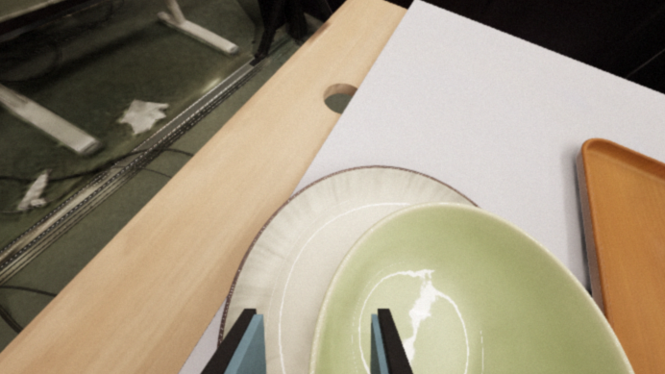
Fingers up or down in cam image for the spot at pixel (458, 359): down
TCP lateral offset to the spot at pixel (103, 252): 0.16 metres left
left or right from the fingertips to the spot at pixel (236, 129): left
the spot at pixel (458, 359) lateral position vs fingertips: 0.07 metres right
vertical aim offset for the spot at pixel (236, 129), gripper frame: 0.08 metres up
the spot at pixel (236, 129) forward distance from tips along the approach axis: 0.15 metres
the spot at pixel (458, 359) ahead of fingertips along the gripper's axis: 0.04 metres
